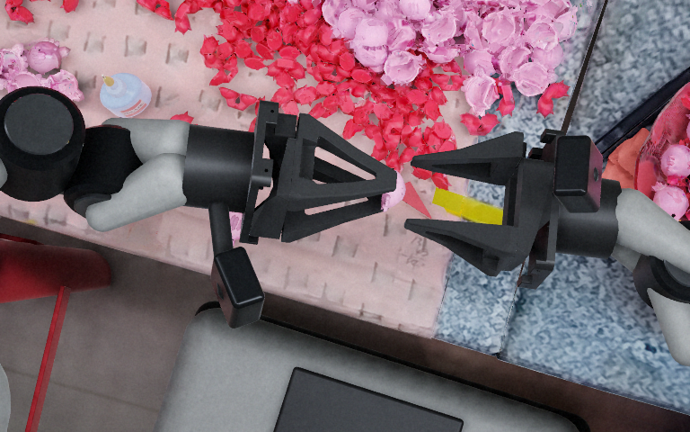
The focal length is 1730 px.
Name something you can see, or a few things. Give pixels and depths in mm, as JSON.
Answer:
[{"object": "red plastic stool", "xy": [45, 263], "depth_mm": 1973}, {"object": "long black bar", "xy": [664, 93], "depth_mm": 1434}, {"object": "pink half shell", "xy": [42, 58], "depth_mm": 1466}]

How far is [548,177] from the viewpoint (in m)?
1.201

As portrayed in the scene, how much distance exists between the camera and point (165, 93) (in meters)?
1.468

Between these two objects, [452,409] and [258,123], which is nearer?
[258,123]

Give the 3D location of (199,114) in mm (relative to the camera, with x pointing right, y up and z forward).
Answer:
(-123, 85, 1463)

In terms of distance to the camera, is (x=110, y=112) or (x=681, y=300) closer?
(x=681, y=300)

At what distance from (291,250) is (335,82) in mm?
146

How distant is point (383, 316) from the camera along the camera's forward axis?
1.431 m

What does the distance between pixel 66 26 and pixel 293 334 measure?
60.0 centimetres

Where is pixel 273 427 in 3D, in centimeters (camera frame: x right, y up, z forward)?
(-8.0, -23.6, 194.2)

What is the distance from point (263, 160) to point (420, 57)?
29.1 centimetres

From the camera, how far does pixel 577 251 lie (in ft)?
4.003

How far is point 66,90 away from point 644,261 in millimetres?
533

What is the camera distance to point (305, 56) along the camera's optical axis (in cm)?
145.8

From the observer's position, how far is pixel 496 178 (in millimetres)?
1251

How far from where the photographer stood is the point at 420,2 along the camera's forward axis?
1.402 m

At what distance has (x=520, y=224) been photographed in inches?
46.83

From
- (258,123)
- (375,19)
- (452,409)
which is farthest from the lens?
(452,409)
